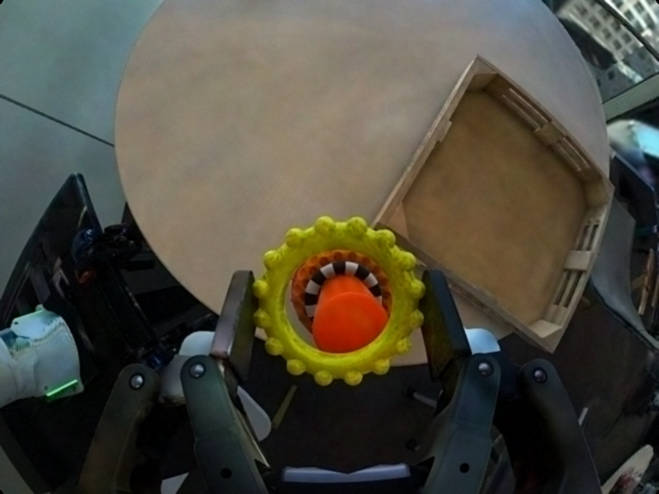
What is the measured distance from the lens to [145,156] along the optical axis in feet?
1.087

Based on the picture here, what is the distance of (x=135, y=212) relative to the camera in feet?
1.088

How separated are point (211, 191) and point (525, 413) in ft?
1.191

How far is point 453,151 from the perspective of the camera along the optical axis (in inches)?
12.74

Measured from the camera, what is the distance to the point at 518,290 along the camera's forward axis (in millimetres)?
323

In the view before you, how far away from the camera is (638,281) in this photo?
880 mm

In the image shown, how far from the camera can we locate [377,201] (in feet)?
1.078

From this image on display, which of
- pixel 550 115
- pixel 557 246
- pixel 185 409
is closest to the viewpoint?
pixel 185 409

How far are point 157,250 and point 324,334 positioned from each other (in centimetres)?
30.3

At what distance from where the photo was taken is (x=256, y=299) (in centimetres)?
10.8

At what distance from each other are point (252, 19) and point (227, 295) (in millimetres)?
453

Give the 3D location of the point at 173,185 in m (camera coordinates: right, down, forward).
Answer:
(-0.208, -0.082, 0.331)

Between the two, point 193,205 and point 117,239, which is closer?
point 193,205

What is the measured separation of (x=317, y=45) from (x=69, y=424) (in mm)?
950

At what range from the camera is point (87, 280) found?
0.373 m

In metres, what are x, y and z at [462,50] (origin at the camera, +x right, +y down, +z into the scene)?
(0.205, -0.304, 0.327)

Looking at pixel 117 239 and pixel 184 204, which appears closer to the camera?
pixel 184 204
